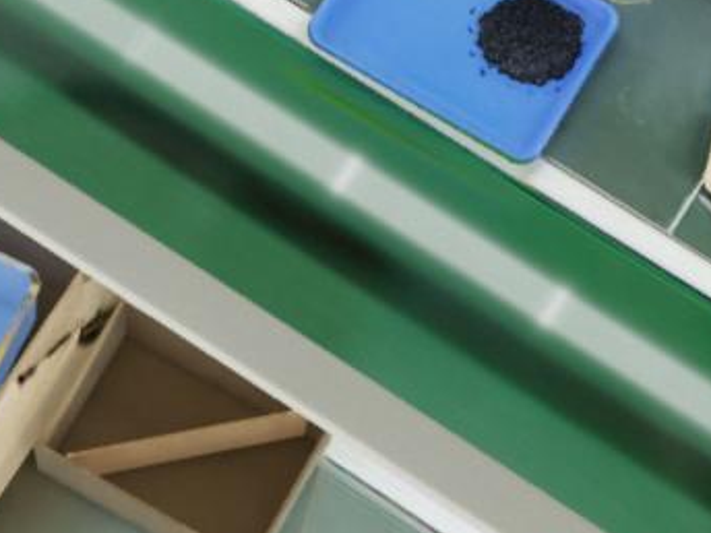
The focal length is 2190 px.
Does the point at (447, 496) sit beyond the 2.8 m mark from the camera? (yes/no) No
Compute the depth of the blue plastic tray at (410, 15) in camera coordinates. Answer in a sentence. It's 2.81 m away.
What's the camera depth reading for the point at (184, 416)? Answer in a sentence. I'd estimate 2.62 m.
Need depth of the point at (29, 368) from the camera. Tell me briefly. Estimated at 2.47 m.
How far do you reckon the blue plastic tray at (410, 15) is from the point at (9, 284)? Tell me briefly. Roughly 0.63 m.
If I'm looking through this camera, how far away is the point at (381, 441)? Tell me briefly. 1.55 m.
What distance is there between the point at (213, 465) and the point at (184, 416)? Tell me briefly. 0.07 m or so.
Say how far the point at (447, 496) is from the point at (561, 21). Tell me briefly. Around 1.37 m, point to point.
